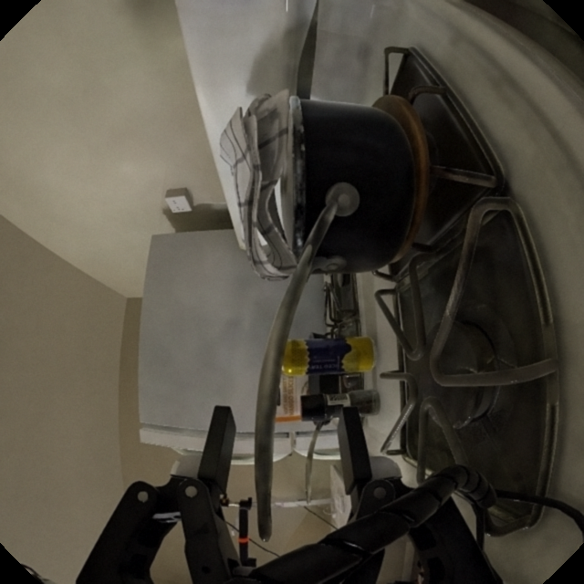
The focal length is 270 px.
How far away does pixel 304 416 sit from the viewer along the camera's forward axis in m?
0.35

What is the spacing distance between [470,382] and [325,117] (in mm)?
197

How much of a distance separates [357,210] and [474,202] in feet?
0.32

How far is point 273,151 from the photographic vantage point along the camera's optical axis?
157 millimetres

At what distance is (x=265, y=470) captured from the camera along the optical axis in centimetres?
7.7

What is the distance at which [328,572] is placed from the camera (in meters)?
0.03

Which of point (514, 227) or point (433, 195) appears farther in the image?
point (433, 195)

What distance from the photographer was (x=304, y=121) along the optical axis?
15.4 centimetres

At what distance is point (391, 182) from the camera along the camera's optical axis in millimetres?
160

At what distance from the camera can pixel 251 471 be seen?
63.45 inches

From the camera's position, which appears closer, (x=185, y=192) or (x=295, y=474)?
(x=185, y=192)

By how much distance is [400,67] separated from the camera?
21.4 cm

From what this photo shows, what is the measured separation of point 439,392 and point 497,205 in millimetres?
157

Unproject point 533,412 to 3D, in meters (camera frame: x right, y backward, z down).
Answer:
(0.156, -0.108, 0.078)

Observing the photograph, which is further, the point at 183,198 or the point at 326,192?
the point at 183,198

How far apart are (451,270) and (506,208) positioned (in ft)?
0.32

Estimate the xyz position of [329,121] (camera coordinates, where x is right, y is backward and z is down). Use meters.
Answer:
(0.026, -0.155, -0.117)

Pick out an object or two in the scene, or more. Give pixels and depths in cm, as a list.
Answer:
- black pot (344, 199): 15.9 cm
- white checkered towel (255, 149): 14.7 cm
- grate (511, 377): 9.5 cm
